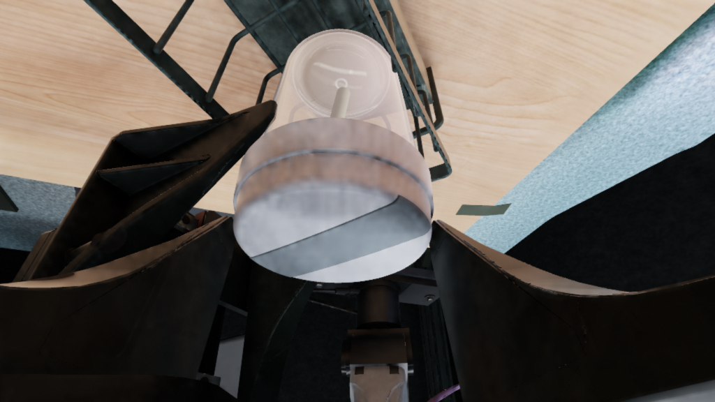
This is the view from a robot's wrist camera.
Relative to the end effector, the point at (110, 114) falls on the left.
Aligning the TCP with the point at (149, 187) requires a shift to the left.
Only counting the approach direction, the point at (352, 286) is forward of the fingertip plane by 12 cm.
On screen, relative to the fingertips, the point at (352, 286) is lower.
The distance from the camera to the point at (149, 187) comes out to 15 cm.
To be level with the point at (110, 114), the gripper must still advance 15 cm.
